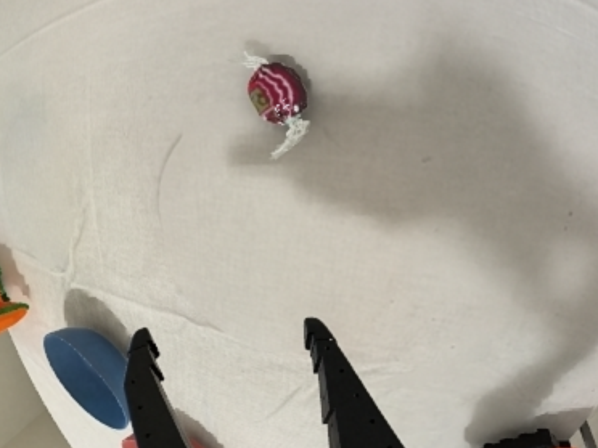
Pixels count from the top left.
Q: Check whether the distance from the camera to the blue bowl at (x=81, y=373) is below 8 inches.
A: No.
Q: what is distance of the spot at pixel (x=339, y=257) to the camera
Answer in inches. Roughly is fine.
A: About 7 inches.
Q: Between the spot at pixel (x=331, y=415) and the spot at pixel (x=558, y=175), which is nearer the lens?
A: The spot at pixel (x=331, y=415).
